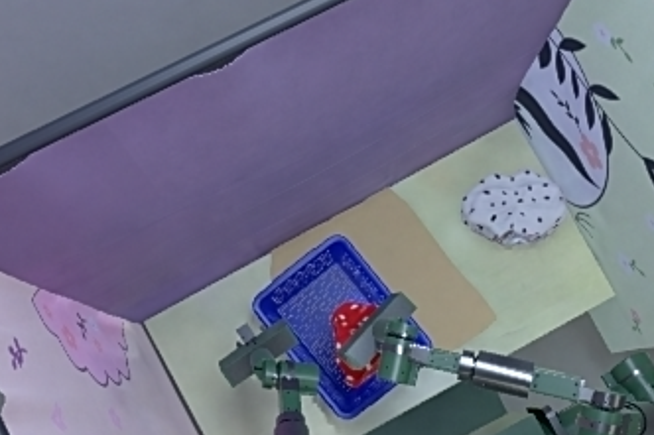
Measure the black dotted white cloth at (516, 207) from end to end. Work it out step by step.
Actual size ≈ 24.1 cm
Edges: (461, 215), (564, 201)
Size in the image = √((564 - 461)² + (215 - 201)²) = 104 px
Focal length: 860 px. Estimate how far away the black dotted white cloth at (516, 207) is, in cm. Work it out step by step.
Distance from the camera = focal length × actual size / size in the image = 860 × 24.1 / 104 = 199.3 cm
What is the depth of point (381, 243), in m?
2.066
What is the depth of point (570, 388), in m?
1.332
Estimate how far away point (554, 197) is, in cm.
200.5
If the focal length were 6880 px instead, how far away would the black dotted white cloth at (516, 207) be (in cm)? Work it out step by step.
Distance from the camera = focal length × actual size / size in the image = 6880 × 24.1 / 104 = 1594.3 cm
